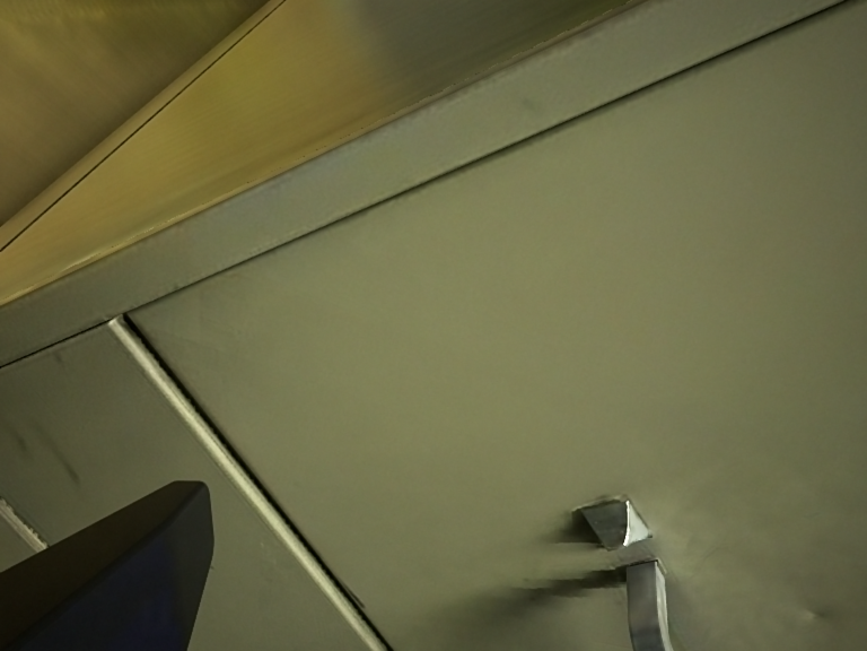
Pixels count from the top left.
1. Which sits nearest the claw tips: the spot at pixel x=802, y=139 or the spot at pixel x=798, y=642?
spot at pixel x=802, y=139
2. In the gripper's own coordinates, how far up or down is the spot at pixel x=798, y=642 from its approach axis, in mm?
down 115
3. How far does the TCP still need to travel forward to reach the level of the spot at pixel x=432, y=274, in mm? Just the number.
109
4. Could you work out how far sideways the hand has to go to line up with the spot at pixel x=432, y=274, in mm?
left 20
